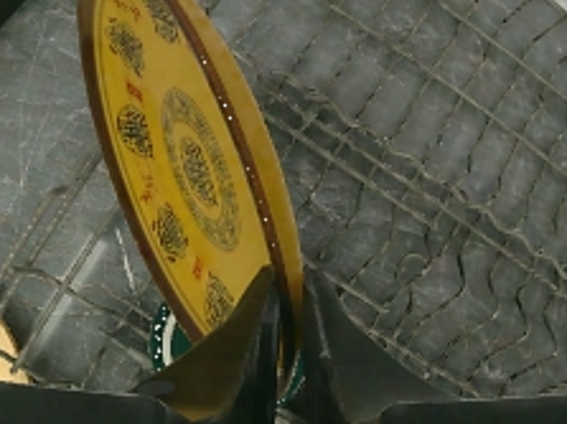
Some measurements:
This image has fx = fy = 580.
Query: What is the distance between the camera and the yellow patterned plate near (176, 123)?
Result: About 0.187 m.
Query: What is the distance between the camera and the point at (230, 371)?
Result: About 0.083 m.
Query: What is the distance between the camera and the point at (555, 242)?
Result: About 0.423 m.
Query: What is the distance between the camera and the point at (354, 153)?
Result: About 0.409 m.
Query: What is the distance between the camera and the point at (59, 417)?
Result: About 0.035 m.
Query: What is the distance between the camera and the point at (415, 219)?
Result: About 0.409 m.
